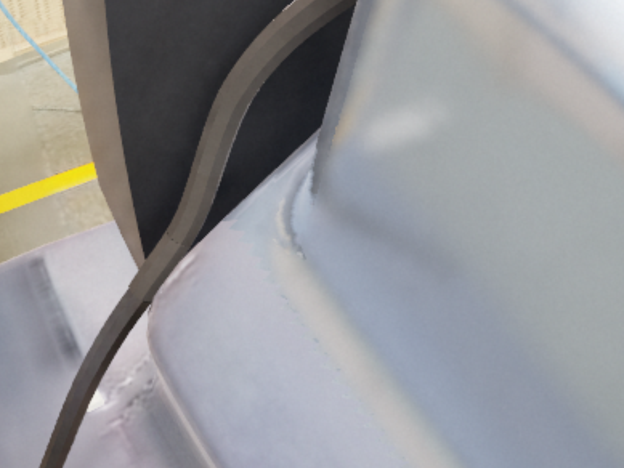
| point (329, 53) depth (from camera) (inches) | 10.7 |
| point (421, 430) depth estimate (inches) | 7.3 |
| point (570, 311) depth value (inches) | 4.0 |
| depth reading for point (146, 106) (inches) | 8.9 |
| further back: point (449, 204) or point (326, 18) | point (326, 18) |
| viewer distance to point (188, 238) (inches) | 9.6 |
